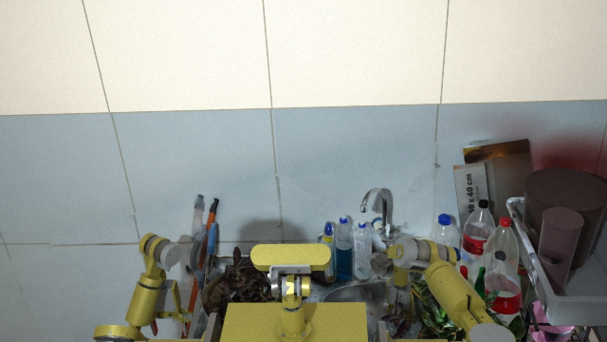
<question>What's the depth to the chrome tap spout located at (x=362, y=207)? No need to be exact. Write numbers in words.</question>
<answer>six feet</answer>
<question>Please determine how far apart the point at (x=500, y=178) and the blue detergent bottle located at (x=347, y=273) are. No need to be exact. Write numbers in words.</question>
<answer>two feet</answer>
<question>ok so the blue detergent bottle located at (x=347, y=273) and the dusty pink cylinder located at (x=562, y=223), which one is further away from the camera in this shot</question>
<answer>the blue detergent bottle</answer>
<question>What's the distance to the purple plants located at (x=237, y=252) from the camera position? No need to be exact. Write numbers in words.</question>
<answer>six feet</answer>
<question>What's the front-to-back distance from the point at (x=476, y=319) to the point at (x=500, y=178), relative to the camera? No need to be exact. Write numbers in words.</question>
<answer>two feet</answer>
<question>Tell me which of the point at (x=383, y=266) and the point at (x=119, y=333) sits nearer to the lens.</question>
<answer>the point at (x=119, y=333)</answer>
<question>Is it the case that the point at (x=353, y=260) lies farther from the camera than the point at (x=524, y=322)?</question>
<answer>yes</answer>
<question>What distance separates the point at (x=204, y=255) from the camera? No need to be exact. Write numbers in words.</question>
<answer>seven feet</answer>
